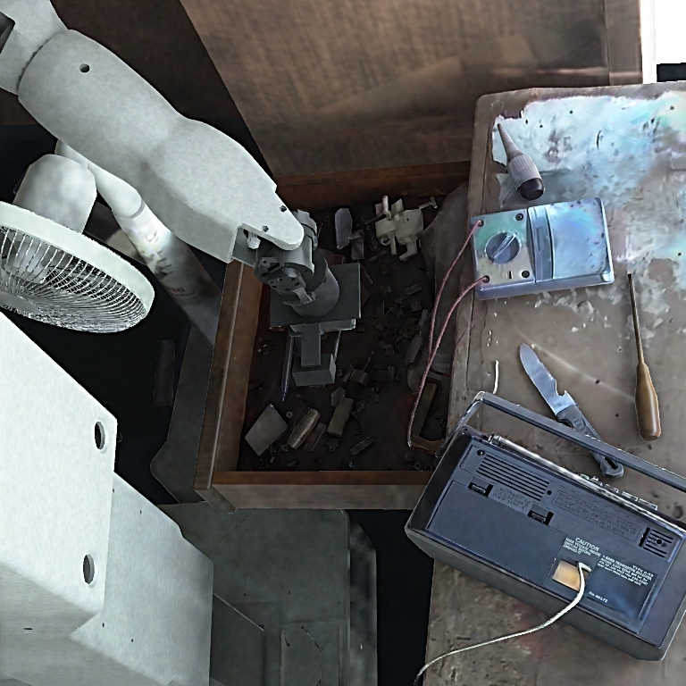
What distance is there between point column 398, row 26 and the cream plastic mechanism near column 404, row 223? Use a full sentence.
distance from point column 398, row 26 to the cream plastic mechanism near column 404, row 223 is roughly 0.24 m
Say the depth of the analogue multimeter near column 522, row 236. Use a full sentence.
The analogue multimeter near column 522, row 236 sits 1.42 m from the camera.
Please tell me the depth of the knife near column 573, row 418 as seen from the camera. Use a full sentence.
In this image, the depth of the knife near column 573, row 418 is roughly 1.35 m.
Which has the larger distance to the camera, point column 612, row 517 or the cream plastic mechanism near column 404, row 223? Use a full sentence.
Between point column 612, row 517 and the cream plastic mechanism near column 404, row 223, the greater distance from the camera belongs to the cream plastic mechanism near column 404, row 223.
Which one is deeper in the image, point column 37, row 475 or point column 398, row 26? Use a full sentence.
Out of point column 398, row 26 and point column 37, row 475, the one further from the camera is point column 398, row 26.
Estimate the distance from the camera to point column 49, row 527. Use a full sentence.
The camera is separated from point column 49, row 527 by 1.04 m.
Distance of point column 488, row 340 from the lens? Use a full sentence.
Relative to the camera, point column 488, row 340 sits at a depth of 1.42 m.
